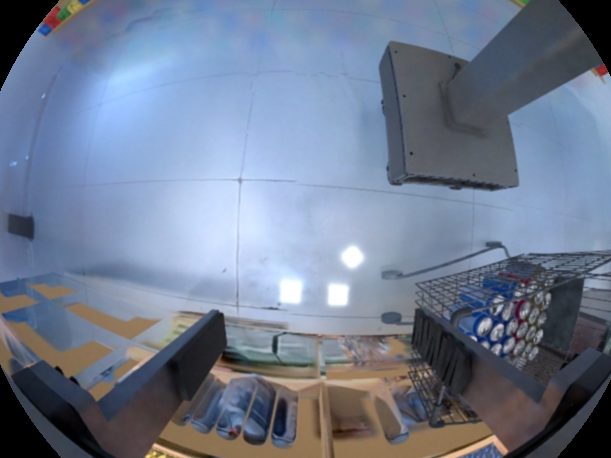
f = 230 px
In this picture, how far from the camera is the grey wire shopping cart at column 563, row 292?
[A] 40.6 cm
[B] 28.3 cm
[A] 40.6 cm
What's the camera depth reading for pixel column 439, row 160?
[A] 34.8 cm
[B] 61.6 cm
[C] 109.0 cm
[B] 61.6 cm
Along the viewing direction, how far away is pixel column 210, row 429?
[A] 20.7 cm
[B] 10.9 cm
[C] 39.3 cm
[D] 74.7 cm
[C] 39.3 cm
Is pixel column 487, row 72 nearer the camera than pixel column 390, row 71 is?
[A] Yes
[B] No
[A] Yes
How far from the camera would you say pixel column 384, row 83 is?
[A] 142.3 cm
[B] 73.7 cm
[C] 274.9 cm
[D] 38.2 cm
[B] 73.7 cm
the depth at pixel column 546, row 310?
[A] 221.0 cm
[B] 21.4 cm
[C] 101.4 cm
[D] 46.5 cm
[D] 46.5 cm
